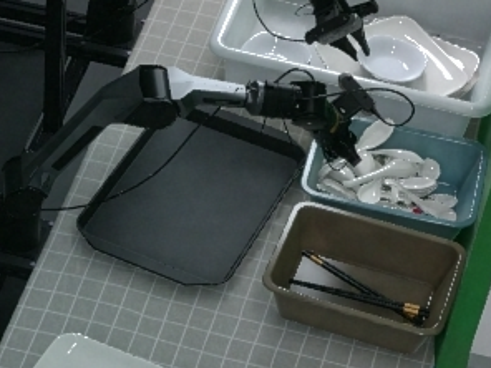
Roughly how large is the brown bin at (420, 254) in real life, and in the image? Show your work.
Physical span ≈ 30.0 cm
Opposite edges: (273, 251), (452, 304)
Apparent span = √((452 − 273)² + (304 − 251)²) = 187 px
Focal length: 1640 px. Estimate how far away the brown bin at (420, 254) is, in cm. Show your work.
Distance = focal length × physical span ÷ apparent span = 1640 × 30.0 ÷ 187 = 263.1 cm
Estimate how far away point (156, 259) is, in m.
2.808
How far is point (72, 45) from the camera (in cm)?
321.3
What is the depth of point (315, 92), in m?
2.627
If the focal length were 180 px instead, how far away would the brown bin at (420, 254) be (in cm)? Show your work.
Distance = focal length × physical span ÷ apparent span = 180 × 30.0 ÷ 187 = 28.9 cm
